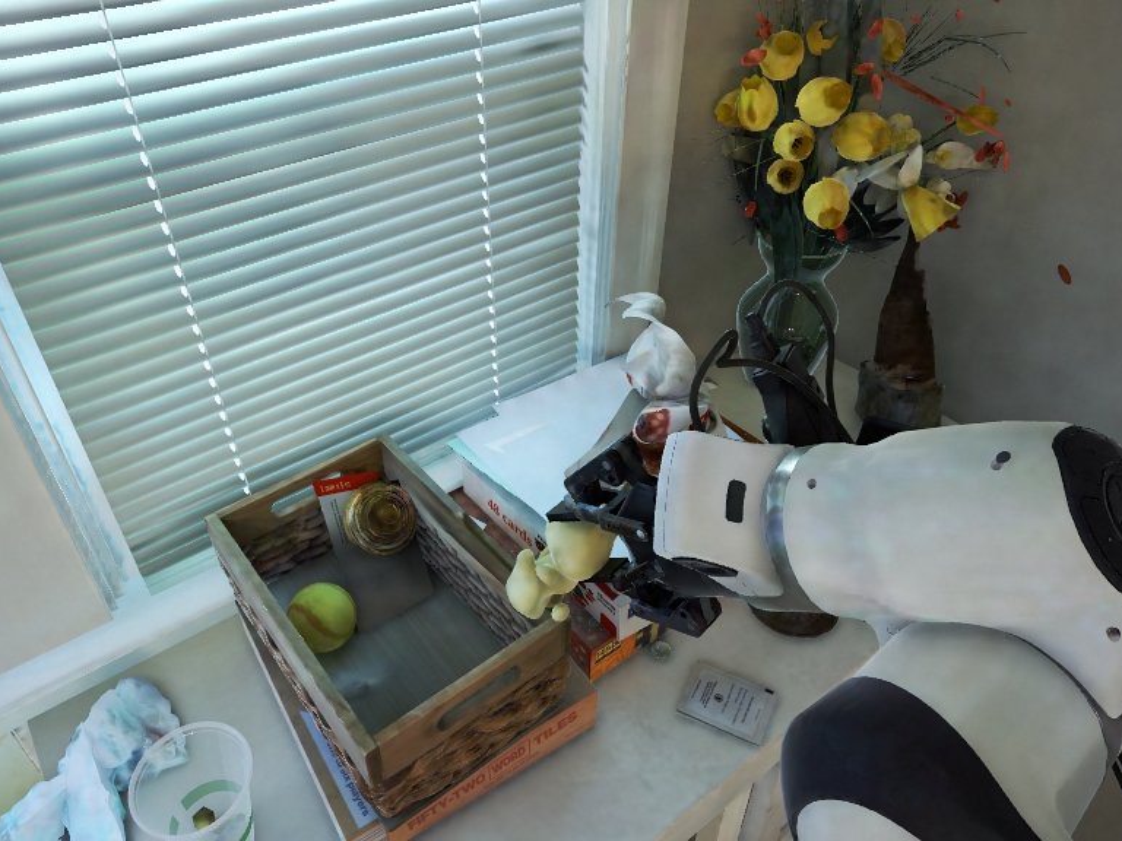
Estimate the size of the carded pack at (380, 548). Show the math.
Real size ≈ 14.1 cm
Edge pixels: (357, 474), (400, 611)
Apparent size = sqrt((400 - 357)^2 + (611 - 474)^2) = 144 px
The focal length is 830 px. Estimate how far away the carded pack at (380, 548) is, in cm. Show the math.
Depth = focal length * real size / apparent size = 830 * 14.1 / 144 = 81.3 cm
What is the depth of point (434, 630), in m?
0.793
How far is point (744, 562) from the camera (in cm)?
40.2
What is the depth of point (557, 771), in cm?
75.0
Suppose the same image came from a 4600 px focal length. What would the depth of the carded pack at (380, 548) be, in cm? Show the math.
Depth = focal length * real size / apparent size = 4600 * 14.1 / 144 = 450.4 cm
